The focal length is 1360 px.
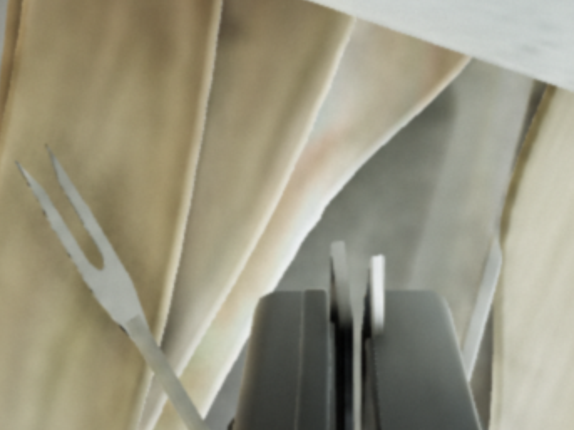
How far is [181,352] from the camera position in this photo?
0.23 metres

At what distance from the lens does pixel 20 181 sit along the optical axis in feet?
0.73

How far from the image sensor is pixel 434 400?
0.08 m

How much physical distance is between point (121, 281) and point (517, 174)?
7.3 centimetres

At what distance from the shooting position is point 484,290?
237 mm

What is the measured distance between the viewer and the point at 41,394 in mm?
222

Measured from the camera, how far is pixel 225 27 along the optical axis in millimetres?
229

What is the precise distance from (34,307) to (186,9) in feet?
0.18

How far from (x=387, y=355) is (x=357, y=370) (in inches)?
7.21

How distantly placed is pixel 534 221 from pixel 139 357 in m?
0.07

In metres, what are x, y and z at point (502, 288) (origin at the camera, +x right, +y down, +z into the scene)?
(0.038, 0.013, 0.239)

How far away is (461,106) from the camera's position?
0.28m

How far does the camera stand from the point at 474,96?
0.893ft

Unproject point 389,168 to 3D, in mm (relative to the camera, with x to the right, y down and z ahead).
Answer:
(21, -10, 283)
